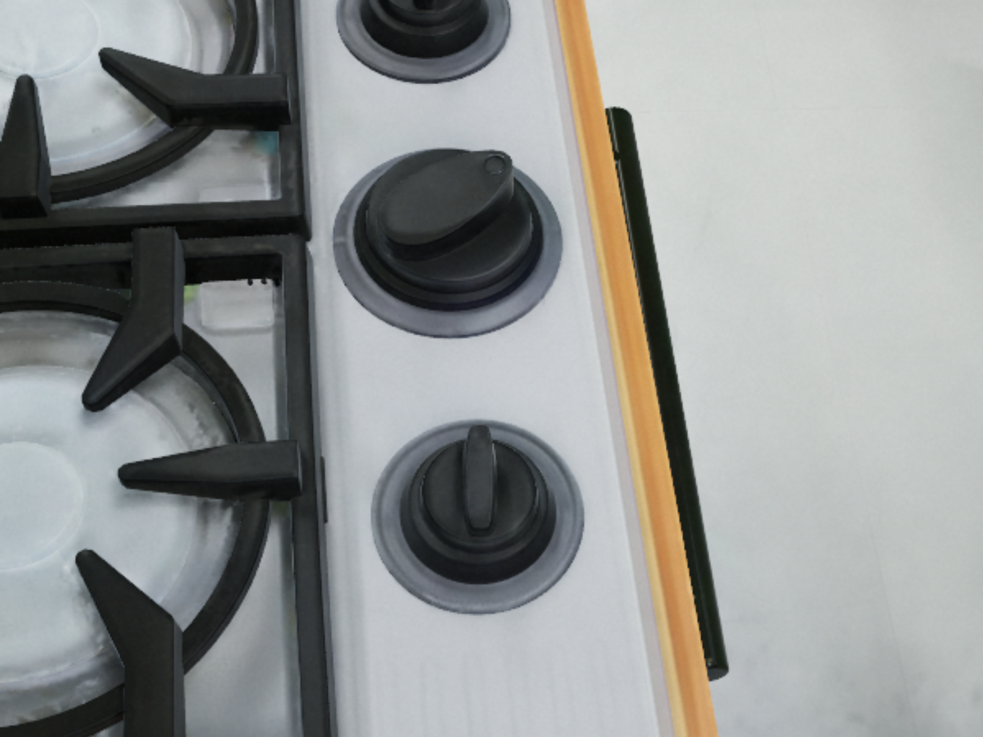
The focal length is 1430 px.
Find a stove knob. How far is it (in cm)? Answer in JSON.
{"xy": [412, 237], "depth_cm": 35.7}
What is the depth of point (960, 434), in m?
1.060
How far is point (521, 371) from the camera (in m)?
0.364
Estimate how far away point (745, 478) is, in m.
1.022
